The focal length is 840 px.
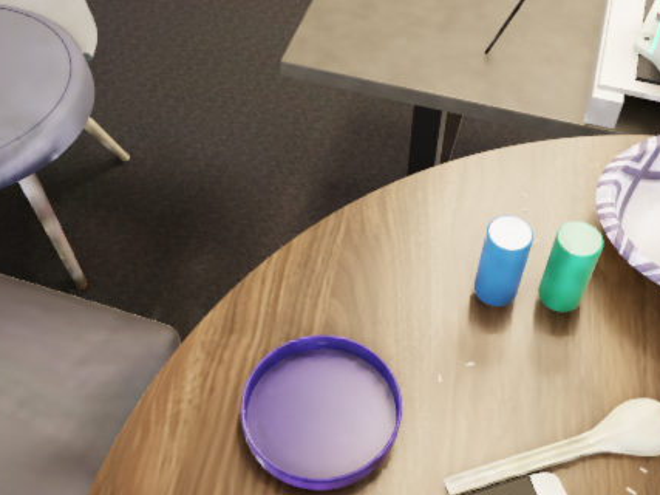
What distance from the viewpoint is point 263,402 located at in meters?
0.505

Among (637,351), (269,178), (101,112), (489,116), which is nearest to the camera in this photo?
(637,351)

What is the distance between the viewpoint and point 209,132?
2.183 m

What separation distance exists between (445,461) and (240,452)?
11.9 centimetres

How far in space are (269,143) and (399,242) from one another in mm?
1610

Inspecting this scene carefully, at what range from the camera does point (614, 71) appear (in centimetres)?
99.9

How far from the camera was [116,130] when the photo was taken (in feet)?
7.169

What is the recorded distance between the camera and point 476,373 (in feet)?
1.705

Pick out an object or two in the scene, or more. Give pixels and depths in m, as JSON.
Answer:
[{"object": "blue cylinder", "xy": [495, 263], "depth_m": 0.516}, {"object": "white spoon", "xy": [656, 433], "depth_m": 0.483}, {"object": "green cylinder", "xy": [566, 251], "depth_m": 0.502}, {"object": "purple lid", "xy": [337, 410], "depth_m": 0.502}]

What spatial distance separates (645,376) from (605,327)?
0.136ft

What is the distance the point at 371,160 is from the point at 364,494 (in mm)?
1693

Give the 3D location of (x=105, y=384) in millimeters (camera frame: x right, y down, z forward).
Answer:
(-343, 210, 1308)

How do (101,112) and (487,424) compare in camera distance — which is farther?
(101,112)

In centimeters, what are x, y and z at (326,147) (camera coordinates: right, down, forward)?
(-0.7, -25.4, 215.1)

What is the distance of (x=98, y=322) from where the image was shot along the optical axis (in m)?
1.377

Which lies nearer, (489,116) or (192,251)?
(489,116)

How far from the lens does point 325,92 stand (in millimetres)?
2281

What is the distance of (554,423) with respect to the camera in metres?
0.498
